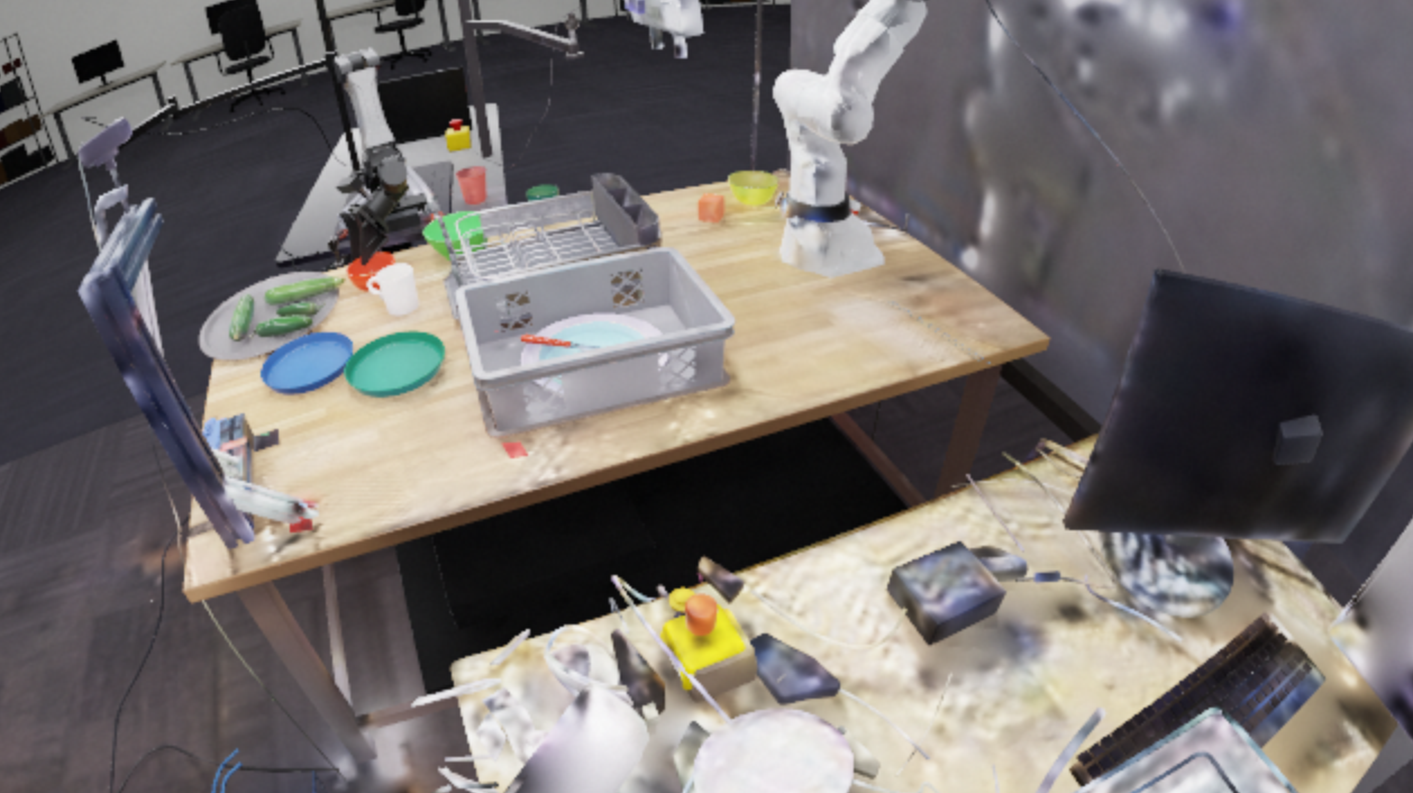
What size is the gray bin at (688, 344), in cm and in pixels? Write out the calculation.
Actual size ≈ 39.8 cm
Edges: (470, 364), (725, 306)
Size in pixels = √((725 − 470)² + (364 − 306)²) = 262 px
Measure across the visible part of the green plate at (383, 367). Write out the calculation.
Actual size ≈ 18.6 cm
Edges: (346, 380), (444, 347)
Size in pixels = √((444 − 346)² + (380 − 347)²) = 103 px
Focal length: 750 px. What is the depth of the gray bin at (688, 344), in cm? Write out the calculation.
Distance = focal length × actual size ÷ size in pixels = 750 × 39.8 ÷ 262 = 113.9 cm
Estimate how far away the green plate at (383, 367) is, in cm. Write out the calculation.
Distance = focal length × actual size ÷ size in pixels = 750 × 18.6 ÷ 103 = 135.4 cm
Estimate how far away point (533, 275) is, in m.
1.258
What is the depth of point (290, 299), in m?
1.519
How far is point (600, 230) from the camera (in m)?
1.557
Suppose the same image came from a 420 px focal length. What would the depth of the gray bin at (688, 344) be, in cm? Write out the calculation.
Distance = focal length × actual size ÷ size in pixels = 420 × 39.8 ÷ 262 = 63.8 cm
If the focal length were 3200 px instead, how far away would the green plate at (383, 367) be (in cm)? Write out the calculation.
Distance = focal length × actual size ÷ size in pixels = 3200 × 18.6 ÷ 103 = 577.9 cm
